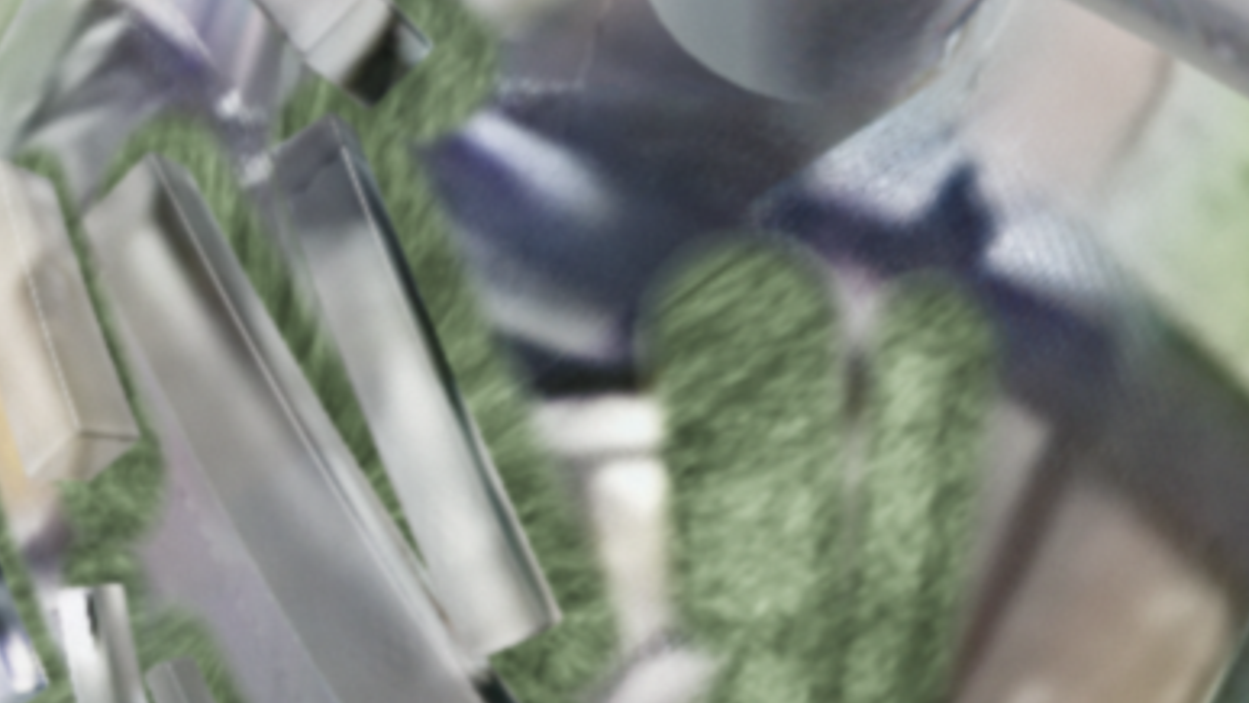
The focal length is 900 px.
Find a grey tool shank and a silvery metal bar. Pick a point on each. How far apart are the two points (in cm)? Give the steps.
Grey tool shank: pixel (443, 449), depth ~ 11.8 cm
Silvery metal bar: pixel (121, 701), depth ~ 12.3 cm
Gap in the image plane ~ 7.5 cm
Depth gap = 12.3 - 11.8 = 0.5 cm
Total distance = sqrt(gap in the image plane**2 + depth gap**2) = sqrt(7.5**2 + 0.5**2) = 7.5 cm
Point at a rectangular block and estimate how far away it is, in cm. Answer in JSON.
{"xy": [50, 317], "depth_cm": 13.0}
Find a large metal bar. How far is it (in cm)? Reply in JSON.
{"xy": [350, 598], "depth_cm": 11.3}
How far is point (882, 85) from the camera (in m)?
0.118
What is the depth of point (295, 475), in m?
0.118
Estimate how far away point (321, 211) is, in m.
0.128
